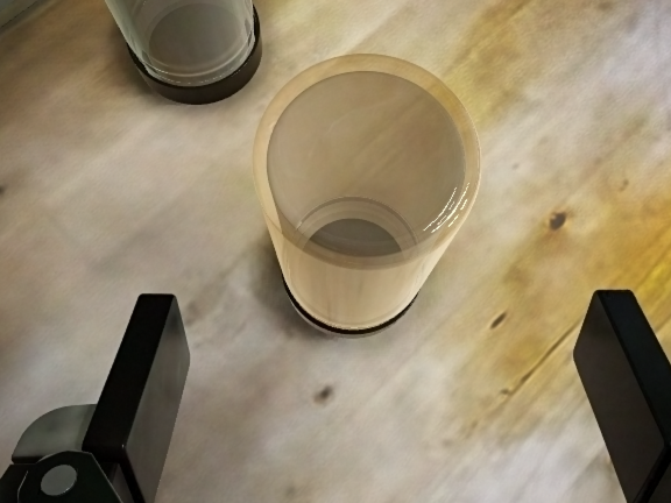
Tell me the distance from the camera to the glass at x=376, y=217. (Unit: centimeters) It's 12.4 cm away.
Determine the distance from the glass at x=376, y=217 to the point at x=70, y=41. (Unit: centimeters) It's about 18.8 cm.
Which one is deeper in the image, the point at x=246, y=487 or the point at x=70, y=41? The point at x=70, y=41 is farther.
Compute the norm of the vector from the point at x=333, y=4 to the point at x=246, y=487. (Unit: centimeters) The distance is about 18.8 cm.
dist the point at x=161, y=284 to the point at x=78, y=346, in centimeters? About 3.5 cm, straight-line.
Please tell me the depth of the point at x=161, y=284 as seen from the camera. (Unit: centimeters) I'd estimate 22.6 cm.
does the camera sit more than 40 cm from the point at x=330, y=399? no
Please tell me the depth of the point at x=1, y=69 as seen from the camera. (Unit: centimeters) That's 24.9 cm.
